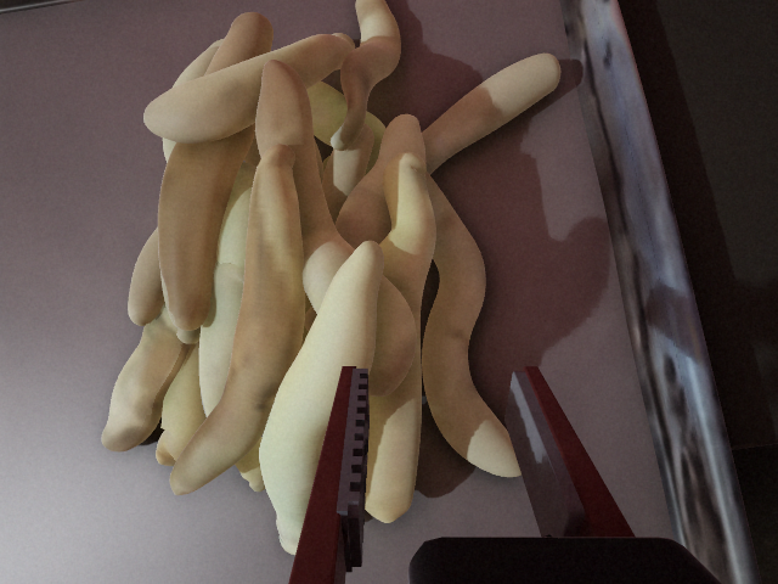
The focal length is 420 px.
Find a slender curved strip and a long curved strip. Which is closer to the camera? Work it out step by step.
Slender curved strip: at (247, 398), depth ≈ 17.4 cm
Long curved strip: at (443, 359), depth ≈ 20.6 cm
Comparison: 17.4 < 20.6
Closer to the camera: slender curved strip
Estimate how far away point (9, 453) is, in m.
0.23
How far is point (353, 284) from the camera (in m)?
0.14
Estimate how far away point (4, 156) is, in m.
0.29
